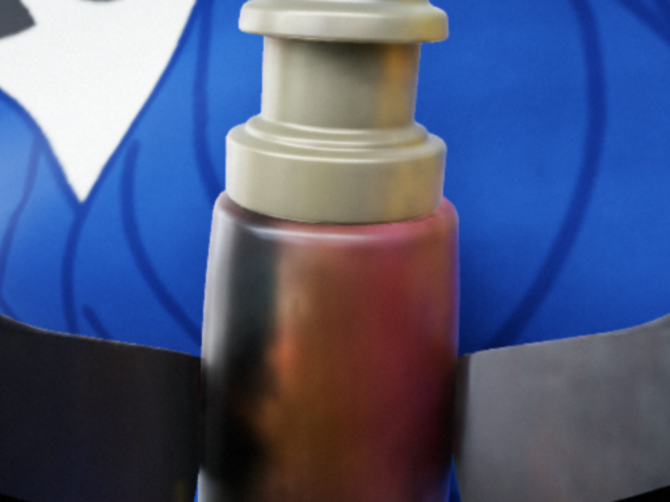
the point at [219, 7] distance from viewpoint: 17.4 cm.
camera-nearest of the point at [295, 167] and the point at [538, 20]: The point at [295, 167].
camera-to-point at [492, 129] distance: 14.6 cm.
